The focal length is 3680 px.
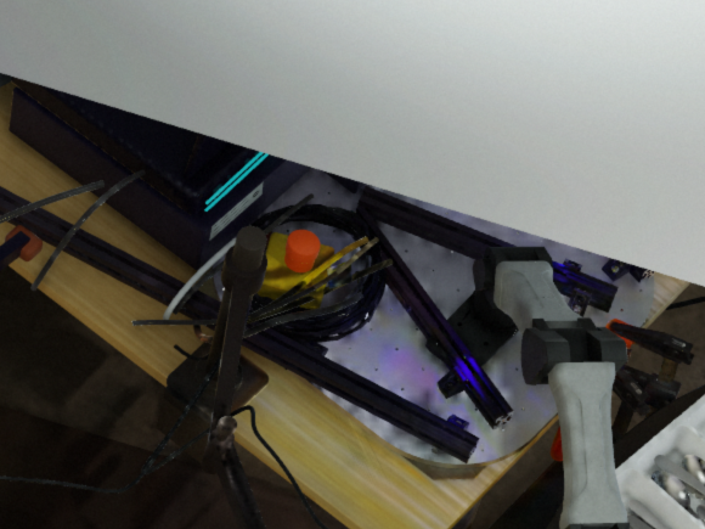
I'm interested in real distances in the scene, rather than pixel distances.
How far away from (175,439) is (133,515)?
0.736m

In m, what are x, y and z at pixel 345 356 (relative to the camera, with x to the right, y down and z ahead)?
(-0.008, 0.109, 4.348)

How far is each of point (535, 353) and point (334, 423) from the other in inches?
14.72

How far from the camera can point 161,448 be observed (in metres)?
4.026

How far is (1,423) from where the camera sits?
16.778ft

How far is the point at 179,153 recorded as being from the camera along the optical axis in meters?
4.332

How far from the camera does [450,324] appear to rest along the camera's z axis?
437.8 centimetres

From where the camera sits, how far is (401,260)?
4.412 metres

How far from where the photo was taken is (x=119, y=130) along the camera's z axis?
4.340 meters

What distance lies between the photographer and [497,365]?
437.7 cm

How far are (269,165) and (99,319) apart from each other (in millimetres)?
276

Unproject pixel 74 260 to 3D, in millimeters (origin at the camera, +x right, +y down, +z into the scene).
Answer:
(-329, -4, 4377)

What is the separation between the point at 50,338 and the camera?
5.208 metres

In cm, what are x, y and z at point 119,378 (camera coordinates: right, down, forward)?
(-32.7, 16.1, 518.6)

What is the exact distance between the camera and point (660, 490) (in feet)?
14.023
